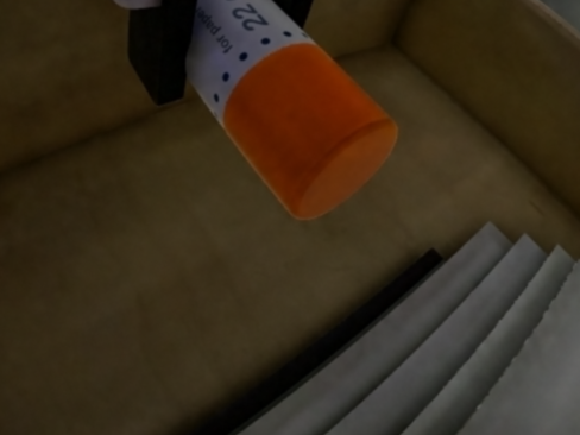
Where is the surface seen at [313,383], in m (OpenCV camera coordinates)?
(0.005, 0.052, 0.133)

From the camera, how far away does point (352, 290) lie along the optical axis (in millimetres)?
170

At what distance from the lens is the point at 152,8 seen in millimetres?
82

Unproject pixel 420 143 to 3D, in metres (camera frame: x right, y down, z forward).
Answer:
(0.069, -0.039, 0.225)

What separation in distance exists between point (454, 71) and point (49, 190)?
9.04 inches

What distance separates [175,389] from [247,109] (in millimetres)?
100

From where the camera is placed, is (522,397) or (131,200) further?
(131,200)

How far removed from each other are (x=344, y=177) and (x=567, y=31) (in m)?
0.18

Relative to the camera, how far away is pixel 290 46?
0.265 feet

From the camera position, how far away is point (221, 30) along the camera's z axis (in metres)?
0.08

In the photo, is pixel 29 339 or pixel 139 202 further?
pixel 139 202

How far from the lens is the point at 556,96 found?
198 millimetres

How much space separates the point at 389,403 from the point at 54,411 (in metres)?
0.11

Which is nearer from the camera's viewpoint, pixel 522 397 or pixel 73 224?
pixel 522 397

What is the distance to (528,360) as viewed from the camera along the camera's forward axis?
0.431 ft

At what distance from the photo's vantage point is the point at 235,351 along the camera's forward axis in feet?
0.49

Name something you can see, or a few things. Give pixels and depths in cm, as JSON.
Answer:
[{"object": "glue stick", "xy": [229, 44], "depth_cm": 8.3}]

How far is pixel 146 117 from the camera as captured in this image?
194mm
